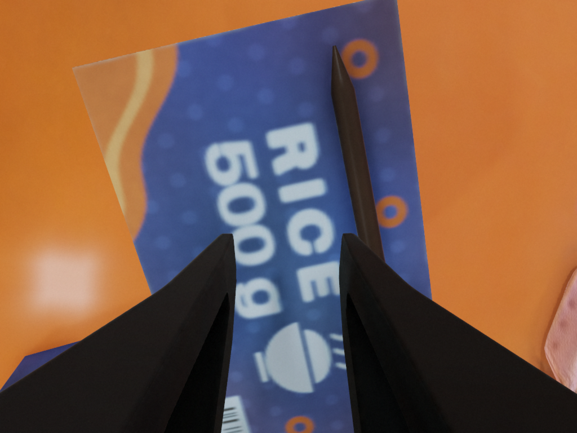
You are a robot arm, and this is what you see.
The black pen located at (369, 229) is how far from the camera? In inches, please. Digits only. 6.4
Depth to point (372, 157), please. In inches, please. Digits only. 6.4
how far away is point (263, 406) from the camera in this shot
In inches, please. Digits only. 7.7
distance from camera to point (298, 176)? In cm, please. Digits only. 16.4
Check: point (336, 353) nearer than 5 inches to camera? nope
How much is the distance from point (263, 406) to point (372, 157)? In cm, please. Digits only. 11.4
